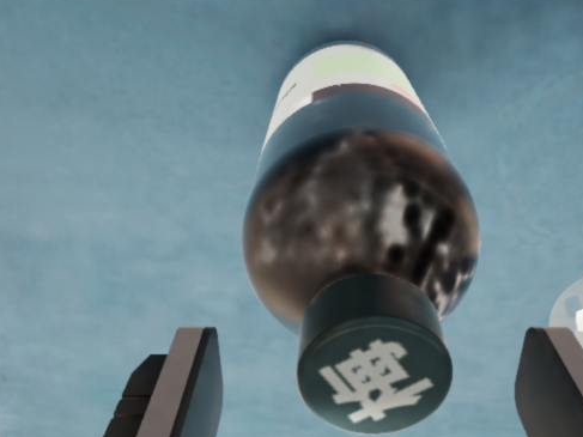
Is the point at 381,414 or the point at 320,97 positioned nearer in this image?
the point at 381,414

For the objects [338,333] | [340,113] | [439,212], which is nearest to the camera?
[338,333]

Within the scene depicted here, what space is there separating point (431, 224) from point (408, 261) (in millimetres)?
11

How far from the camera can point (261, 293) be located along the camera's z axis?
0.460 ft

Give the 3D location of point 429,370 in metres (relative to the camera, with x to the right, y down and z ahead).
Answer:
(0.026, 0.028, 0.100)

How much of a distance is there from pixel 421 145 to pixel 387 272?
3.7cm

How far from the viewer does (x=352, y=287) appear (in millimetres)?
105

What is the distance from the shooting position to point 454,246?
0.415ft

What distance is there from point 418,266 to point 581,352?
3.6 centimetres

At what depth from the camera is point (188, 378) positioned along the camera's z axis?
0.094 meters

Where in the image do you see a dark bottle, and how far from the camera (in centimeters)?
(366,122), 13.9 centimeters

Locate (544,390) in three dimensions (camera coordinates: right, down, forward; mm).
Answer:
(47, 32, 98)

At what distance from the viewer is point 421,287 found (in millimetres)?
119

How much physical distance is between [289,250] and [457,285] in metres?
0.043

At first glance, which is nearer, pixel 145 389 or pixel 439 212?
pixel 145 389

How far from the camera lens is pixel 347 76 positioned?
0.185 meters

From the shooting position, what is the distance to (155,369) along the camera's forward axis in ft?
0.334

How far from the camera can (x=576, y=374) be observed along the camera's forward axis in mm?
91
